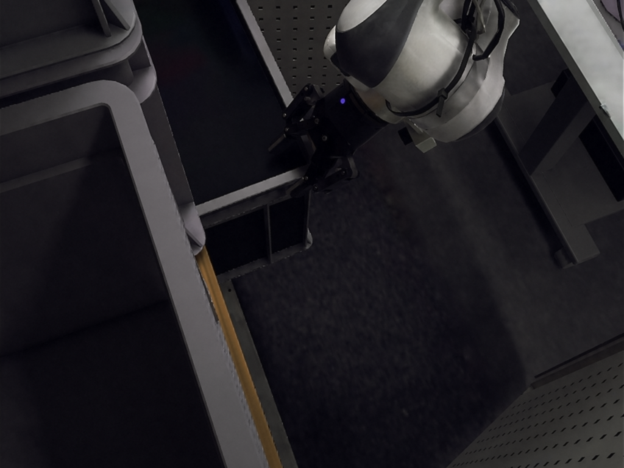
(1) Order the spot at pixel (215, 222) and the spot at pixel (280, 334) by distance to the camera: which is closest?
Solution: spot at pixel (215, 222)
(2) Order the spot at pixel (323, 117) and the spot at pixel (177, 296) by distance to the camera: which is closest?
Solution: spot at pixel (177, 296)
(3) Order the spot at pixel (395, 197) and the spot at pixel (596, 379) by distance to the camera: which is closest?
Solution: spot at pixel (596, 379)
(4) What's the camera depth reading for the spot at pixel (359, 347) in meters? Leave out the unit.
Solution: 1.719
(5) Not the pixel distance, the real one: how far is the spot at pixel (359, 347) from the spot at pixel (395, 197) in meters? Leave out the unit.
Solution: 0.423
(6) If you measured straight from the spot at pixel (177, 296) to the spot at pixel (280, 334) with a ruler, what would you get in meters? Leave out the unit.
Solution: 1.434
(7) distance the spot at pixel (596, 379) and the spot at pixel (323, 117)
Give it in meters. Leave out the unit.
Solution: 0.629
